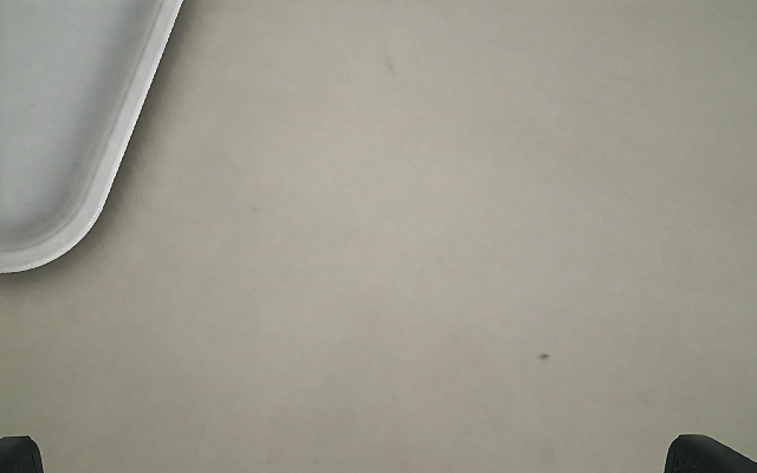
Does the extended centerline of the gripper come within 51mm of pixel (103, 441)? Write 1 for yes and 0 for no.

0

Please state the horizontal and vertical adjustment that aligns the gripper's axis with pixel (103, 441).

Left by 84mm, then down by 60mm.

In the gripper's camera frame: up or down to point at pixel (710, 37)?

Up.

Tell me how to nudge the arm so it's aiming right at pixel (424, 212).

Right by 24mm, then up by 6mm.

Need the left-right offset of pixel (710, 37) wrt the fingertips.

Right by 141mm.

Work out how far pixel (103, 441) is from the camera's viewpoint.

Roughly 252mm.

